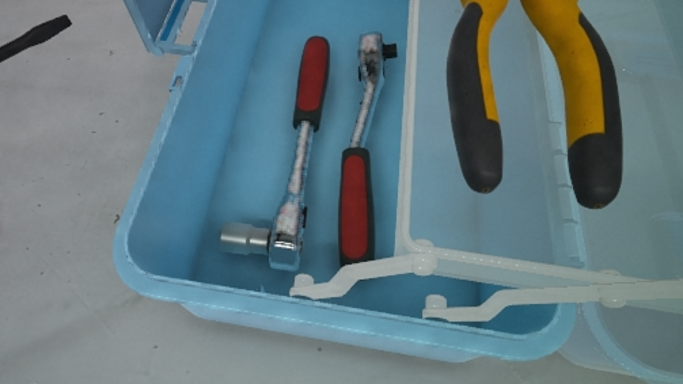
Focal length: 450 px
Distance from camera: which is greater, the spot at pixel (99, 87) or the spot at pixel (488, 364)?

the spot at pixel (99, 87)

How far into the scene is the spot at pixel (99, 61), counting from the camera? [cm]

28.5 cm

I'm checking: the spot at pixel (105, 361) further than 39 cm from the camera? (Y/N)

N

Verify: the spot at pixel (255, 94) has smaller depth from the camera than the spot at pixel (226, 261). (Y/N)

N

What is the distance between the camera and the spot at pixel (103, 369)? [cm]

20.2 cm

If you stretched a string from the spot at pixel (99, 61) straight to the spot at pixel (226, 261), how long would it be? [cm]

17.2 cm

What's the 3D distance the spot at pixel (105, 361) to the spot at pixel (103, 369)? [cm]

0.3 cm

